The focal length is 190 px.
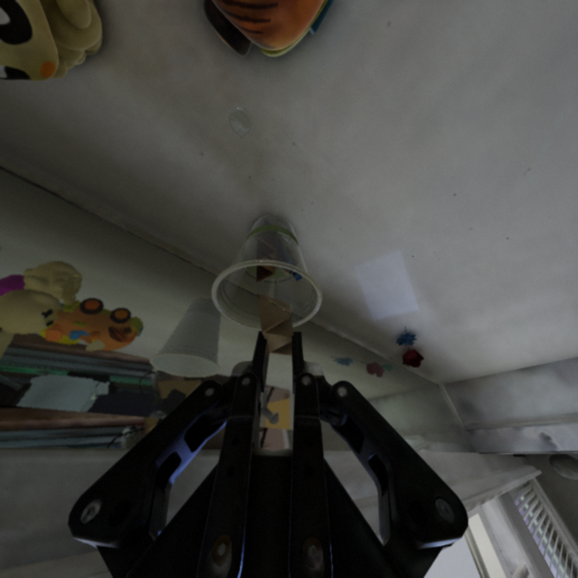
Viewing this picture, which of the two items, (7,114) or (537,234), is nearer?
(7,114)

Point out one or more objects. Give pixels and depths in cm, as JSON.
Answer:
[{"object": "brown angular ornament", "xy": [277, 327], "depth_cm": 13.4}, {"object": "glass pebble", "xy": [244, 119], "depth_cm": 15.6}]

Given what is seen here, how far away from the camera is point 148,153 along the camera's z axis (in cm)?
18.0

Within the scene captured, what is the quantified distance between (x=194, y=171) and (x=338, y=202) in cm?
15.4

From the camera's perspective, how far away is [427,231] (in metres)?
0.244

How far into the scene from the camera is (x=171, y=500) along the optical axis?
0.447 ft

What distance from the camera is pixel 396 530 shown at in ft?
0.213

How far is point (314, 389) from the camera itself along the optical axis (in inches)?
3.93

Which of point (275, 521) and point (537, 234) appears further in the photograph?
point (537, 234)

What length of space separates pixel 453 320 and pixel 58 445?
0.573 m

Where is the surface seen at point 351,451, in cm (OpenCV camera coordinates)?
(8.7, 22.9, 26.7)

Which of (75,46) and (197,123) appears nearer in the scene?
(75,46)

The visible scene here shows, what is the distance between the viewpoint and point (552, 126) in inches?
6.60

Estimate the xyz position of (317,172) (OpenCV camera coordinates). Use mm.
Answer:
(29, -118, 193)

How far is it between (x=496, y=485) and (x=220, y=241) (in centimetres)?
88.2

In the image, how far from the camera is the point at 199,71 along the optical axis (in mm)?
142

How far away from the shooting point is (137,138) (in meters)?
0.171

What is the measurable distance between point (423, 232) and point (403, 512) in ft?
0.888
